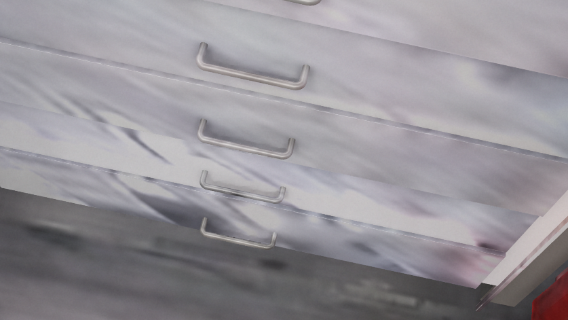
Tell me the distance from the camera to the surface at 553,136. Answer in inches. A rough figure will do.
32

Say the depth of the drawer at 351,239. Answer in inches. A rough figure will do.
44

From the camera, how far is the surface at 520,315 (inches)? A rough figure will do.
51

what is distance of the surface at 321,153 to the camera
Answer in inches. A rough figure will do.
36

